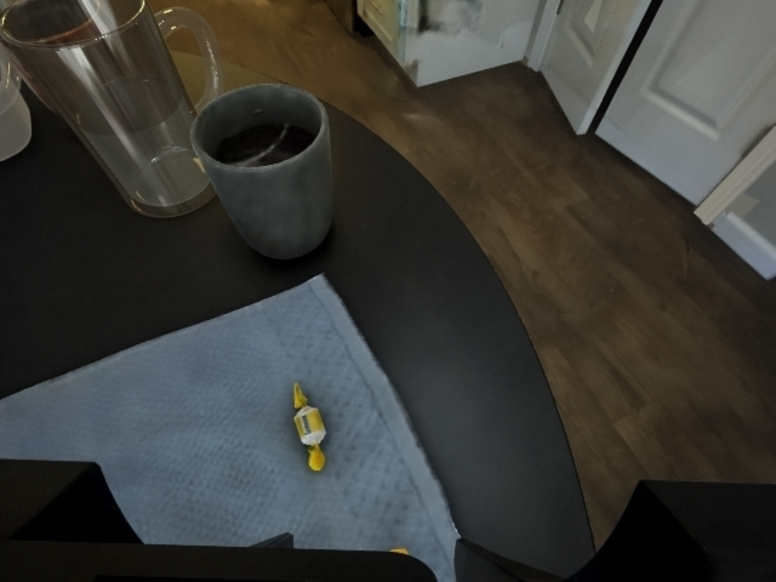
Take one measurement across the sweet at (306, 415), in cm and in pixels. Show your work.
Physical size ≈ 5.4 cm
Edge pixels: (295, 382), (323, 465)
Size in pixels = √((323 − 295)² + (465 − 382)²) = 88 px
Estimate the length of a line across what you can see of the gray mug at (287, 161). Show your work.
Physical size ≈ 8.5 cm
Edge pixels: (218, 197), (329, 141)
Size in pixels = √((329 − 218)² + (197 − 141)²) = 124 px
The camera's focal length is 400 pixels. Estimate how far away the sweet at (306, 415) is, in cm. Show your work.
Distance = focal length × physical size / size in pixels = 400 × 5.4 / 88 = 24.5 cm
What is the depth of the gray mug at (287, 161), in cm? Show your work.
Distance = focal length × physical size / size in pixels = 400 × 8.5 / 124 = 27.4 cm
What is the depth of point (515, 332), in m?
0.305
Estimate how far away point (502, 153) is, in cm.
153.5
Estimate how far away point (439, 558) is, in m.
0.226
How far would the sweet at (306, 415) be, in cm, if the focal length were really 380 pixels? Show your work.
Distance = focal length × physical size / size in pixels = 380 × 5.4 / 88 = 23.3 cm
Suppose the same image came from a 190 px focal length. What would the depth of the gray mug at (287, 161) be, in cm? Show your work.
Distance = focal length × physical size / size in pixels = 190 × 8.5 / 124 = 13.0 cm
